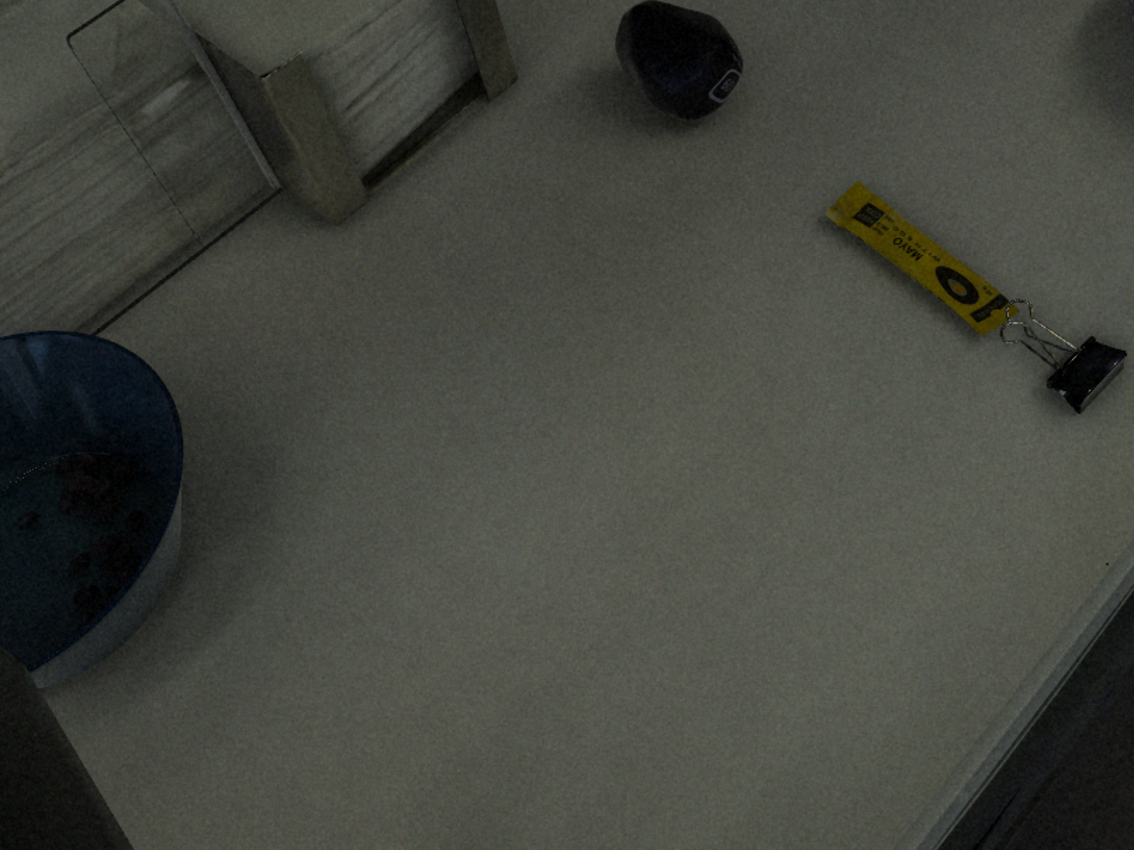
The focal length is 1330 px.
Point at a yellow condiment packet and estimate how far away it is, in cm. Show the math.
Location: (918, 251)
Edge pixels: (839, 196), (1002, 323)
Size in the image = sqrt((1002 - 839)^2 + (323 - 196)^2) = 207 px
Real size: about 10.6 cm
Depth = focal length * real size / size in the image = 1330 * 10.6 / 207 = 68.1 cm
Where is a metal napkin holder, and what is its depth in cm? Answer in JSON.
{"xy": [296, 120], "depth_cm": 65.9}
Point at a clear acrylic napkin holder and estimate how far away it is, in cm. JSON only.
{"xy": [132, 44], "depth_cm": 62.6}
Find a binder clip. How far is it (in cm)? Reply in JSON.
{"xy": [1089, 366], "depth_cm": 59.9}
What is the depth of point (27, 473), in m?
0.647
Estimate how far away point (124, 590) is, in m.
0.531
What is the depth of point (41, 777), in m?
0.102
